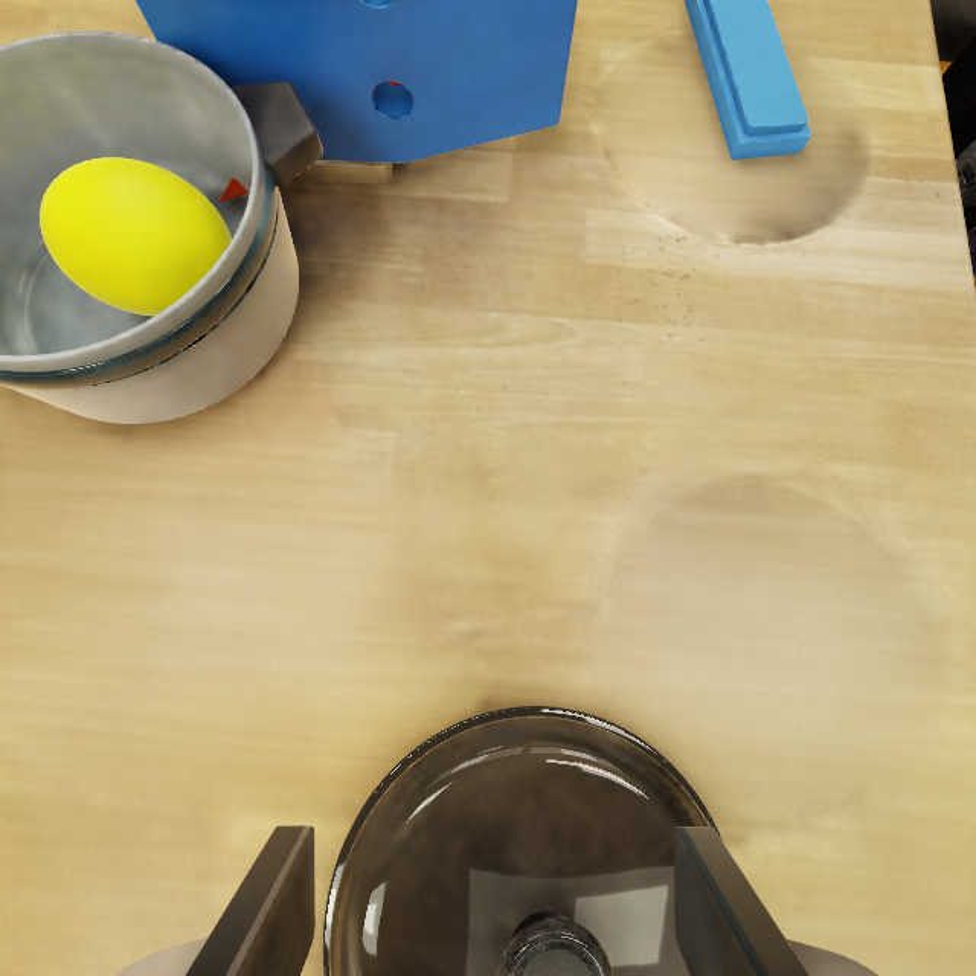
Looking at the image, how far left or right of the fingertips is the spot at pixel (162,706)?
111 millimeters to the left
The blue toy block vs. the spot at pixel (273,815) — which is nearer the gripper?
the spot at pixel (273,815)
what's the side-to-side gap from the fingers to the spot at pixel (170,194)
107 millimeters to the left
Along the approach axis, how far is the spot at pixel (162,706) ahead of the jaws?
82 millimeters
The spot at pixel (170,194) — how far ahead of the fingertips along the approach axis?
81 millimeters
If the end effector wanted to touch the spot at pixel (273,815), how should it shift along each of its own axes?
70 millimeters to the left, 33 millimeters down, 74 millimeters forward
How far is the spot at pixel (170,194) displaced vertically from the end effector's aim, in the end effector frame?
169 millimeters up
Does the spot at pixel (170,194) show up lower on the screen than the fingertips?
no
